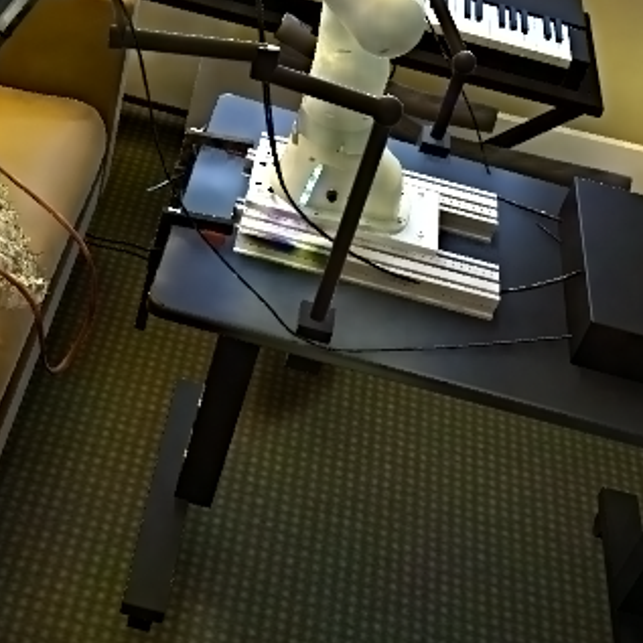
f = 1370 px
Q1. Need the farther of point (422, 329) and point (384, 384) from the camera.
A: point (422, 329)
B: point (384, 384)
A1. B

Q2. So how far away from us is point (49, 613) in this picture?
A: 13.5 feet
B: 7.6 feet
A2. B

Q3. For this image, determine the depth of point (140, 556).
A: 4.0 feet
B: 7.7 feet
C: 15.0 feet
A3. B

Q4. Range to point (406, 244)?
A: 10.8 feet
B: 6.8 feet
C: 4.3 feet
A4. B

